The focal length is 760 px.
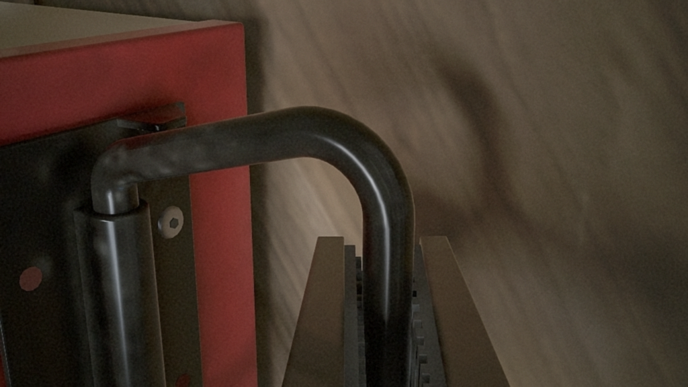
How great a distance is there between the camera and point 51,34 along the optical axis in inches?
6.06

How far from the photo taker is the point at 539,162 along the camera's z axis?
14.9cm

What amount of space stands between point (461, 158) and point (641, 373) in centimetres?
5.5

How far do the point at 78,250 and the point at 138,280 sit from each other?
1.2 cm

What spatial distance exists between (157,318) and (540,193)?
0.078 metres

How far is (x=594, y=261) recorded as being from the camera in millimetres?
149

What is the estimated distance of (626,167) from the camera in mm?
140

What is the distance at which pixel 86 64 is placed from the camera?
5.33 inches

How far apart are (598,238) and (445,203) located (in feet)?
0.107

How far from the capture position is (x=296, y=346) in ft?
0.354

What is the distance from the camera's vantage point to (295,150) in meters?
0.115

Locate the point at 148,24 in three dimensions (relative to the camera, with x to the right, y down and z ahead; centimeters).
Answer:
(-4.4, -3.8, 17.0)

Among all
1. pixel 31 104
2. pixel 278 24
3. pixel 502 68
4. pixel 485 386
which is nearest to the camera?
pixel 485 386

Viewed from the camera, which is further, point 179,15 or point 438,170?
point 179,15

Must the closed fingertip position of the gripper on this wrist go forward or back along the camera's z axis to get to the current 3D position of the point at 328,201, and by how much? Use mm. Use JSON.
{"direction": "forward", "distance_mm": 43}

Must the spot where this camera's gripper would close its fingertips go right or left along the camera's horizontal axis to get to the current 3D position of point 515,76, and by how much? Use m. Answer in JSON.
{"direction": "right", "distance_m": 0.026}

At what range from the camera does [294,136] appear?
0.373 ft

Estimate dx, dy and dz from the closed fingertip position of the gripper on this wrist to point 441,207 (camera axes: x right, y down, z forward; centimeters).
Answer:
(1.4, -1.7, 2.6)

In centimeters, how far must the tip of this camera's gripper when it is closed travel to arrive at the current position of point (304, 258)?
5.6

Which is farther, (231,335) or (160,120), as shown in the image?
(231,335)

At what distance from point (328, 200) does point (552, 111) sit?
0.195ft

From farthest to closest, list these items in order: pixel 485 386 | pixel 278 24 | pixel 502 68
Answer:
pixel 278 24, pixel 502 68, pixel 485 386

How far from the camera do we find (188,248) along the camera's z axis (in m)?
0.164

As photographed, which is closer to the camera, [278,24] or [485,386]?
[485,386]

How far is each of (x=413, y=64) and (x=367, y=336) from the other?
0.064 meters

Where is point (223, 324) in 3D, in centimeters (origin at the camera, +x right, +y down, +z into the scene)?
(-2.9, 3.1, 18.2)

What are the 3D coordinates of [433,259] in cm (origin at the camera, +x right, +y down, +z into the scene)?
(1.5, 1.1, 12.9)
